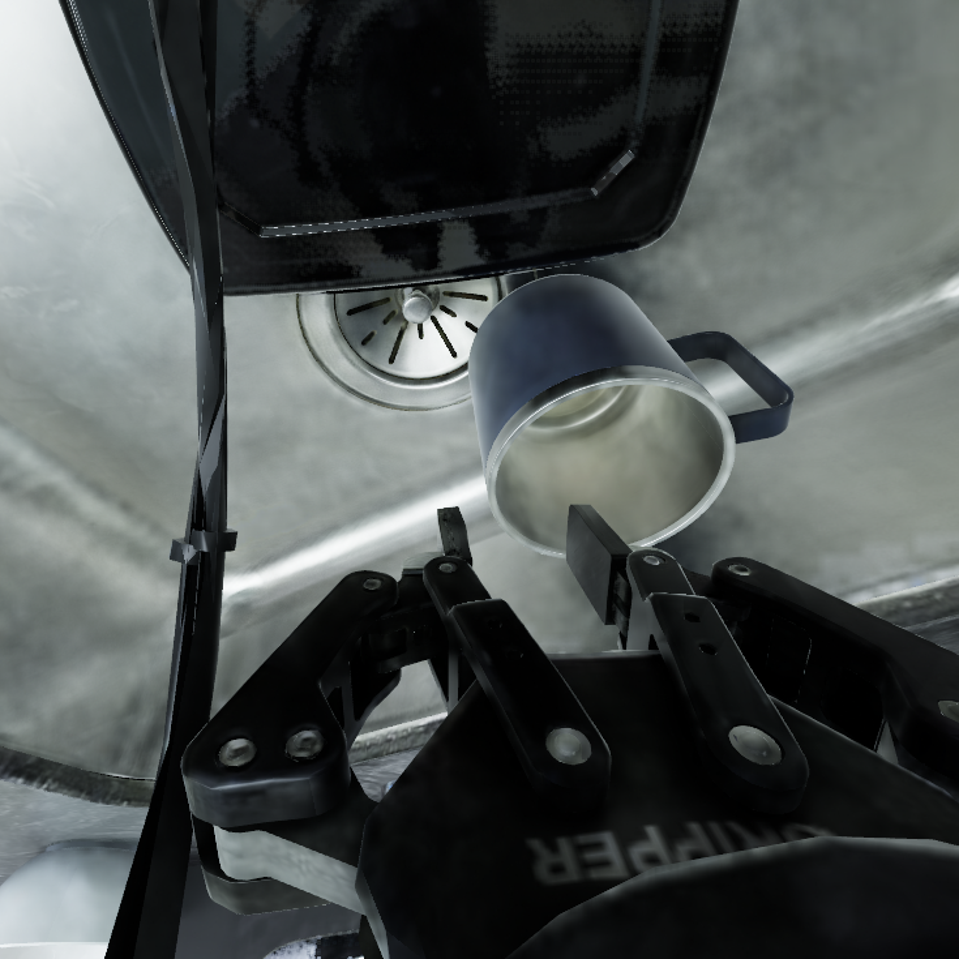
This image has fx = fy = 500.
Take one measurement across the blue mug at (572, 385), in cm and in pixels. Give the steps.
True size ≈ 12.5 cm
Opposite edges: (493, 307), (702, 513)
Size in the image = √((702 − 493)² + (513 − 307)²) = 293 px
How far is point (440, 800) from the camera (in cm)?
6.9
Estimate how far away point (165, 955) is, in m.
0.079
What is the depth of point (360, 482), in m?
0.322
